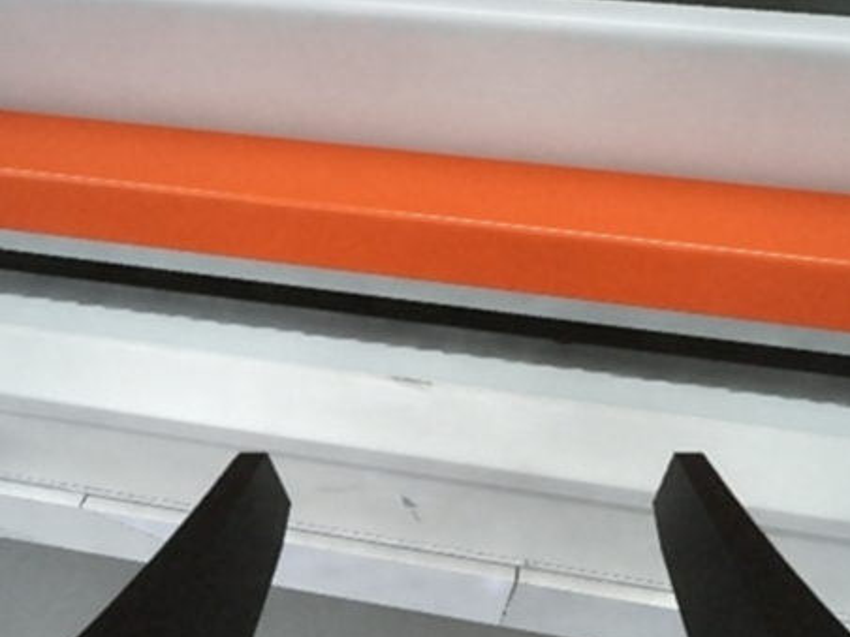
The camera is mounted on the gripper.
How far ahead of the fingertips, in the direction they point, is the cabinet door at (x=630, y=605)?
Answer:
I'd say 10.0 cm.
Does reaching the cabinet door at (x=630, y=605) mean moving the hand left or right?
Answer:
Going by the photo, right.
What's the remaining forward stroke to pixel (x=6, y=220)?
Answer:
6.7 cm in the pointing direction.
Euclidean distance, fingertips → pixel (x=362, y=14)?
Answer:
Looks like 10.3 cm.
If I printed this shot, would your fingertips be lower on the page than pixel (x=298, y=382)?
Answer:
Yes.
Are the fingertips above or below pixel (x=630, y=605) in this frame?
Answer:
In the frame, the fingertips are above pixel (x=630, y=605).
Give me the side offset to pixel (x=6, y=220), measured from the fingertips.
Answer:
Roughly 13.2 cm left for pixel (x=6, y=220).
